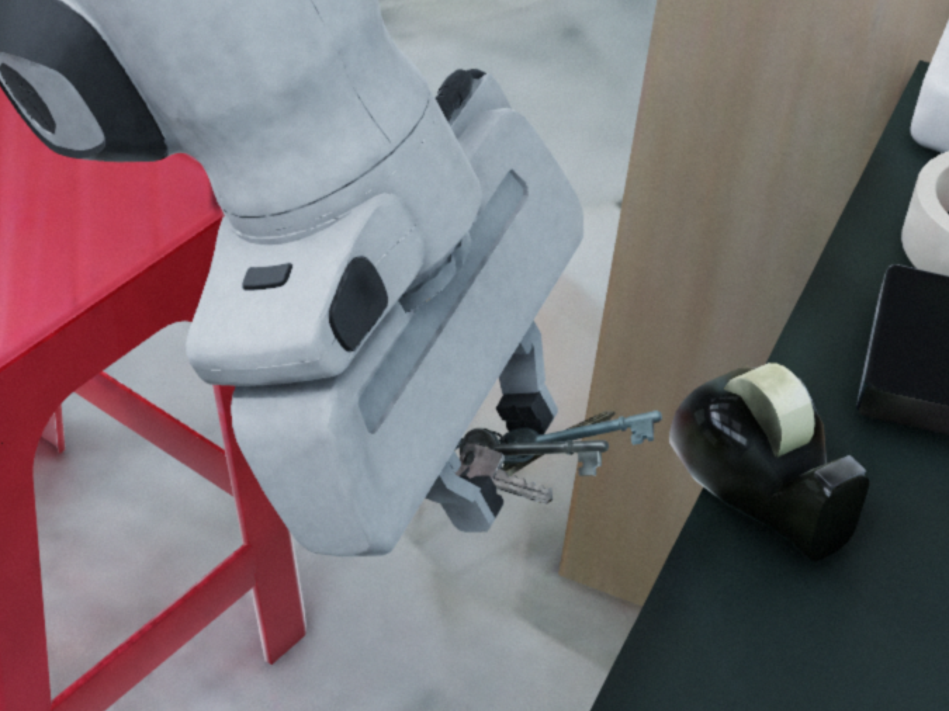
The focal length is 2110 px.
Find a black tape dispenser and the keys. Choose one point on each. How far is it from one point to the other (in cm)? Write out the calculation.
Black tape dispenser: at (730, 415), depth ~ 100.5 cm
Keys: at (519, 451), depth ~ 85.5 cm
Gap in the image plane ~ 11.3 cm
Depth gap = 100.5 - 85.5 = 15.0 cm
Distance = sqrt(gap in the image plane**2 + depth gap**2) = sqrt(11.3**2 + 15.0**2) = 18.8 cm
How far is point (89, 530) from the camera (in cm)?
178.2
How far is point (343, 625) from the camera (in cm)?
172.5
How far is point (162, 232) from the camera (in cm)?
135.8
